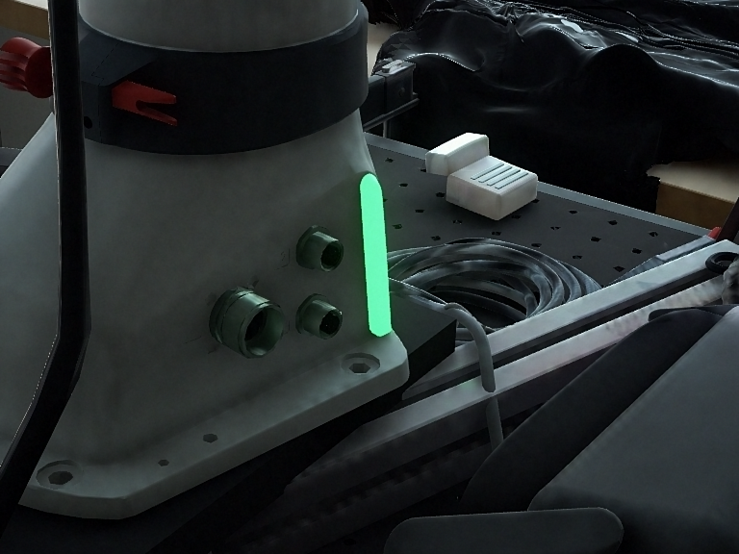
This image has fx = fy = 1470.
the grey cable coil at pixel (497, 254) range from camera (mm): 763
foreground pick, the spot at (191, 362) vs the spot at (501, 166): spot at (191, 362)
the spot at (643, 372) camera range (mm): 585
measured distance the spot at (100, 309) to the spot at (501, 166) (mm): 409
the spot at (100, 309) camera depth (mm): 517
